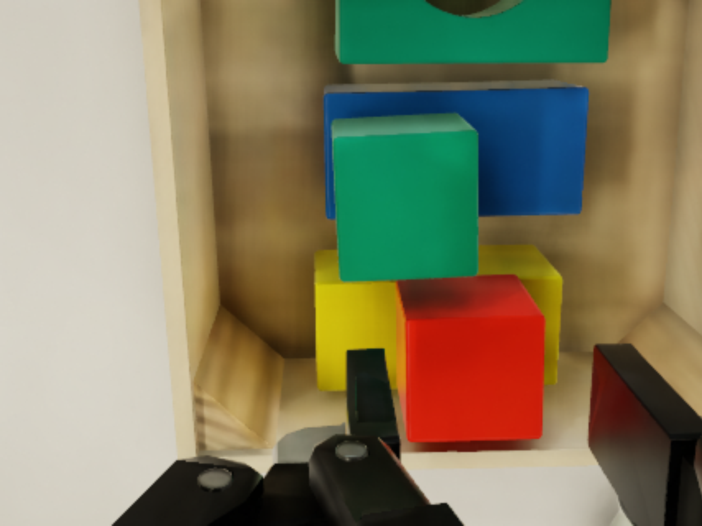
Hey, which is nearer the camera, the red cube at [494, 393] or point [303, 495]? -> Point [303, 495] is closer.
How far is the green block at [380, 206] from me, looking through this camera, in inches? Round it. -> About 7 in.
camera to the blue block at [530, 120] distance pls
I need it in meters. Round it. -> The camera is 0.20 m from the blue block at [530, 120].
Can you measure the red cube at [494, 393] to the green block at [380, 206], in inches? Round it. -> Approximately 2 in.
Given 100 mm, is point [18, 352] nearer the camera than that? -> No
